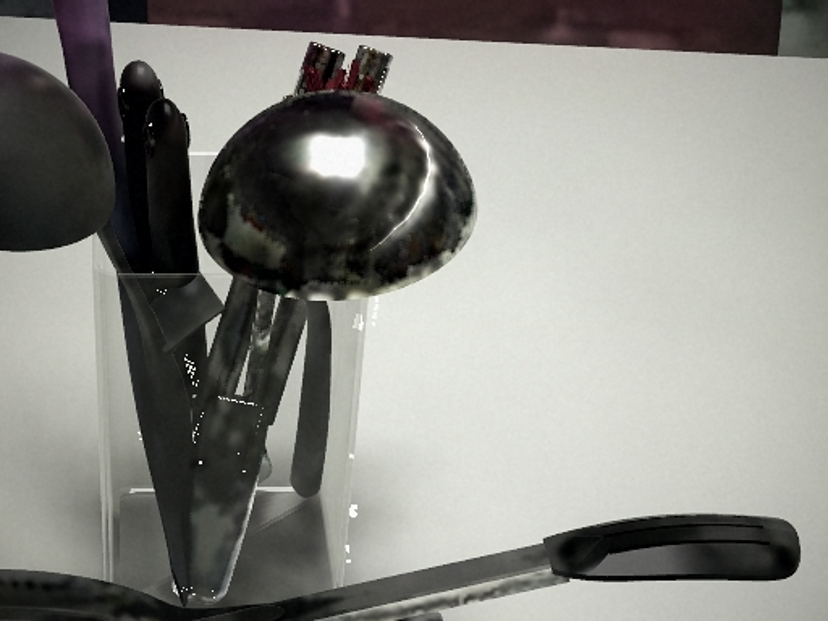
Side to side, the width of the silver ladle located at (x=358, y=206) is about 3.4 inches.
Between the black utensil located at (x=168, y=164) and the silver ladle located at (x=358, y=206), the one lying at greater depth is the black utensil.
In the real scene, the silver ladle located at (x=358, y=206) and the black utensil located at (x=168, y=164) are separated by 7.2 inches, point to point.
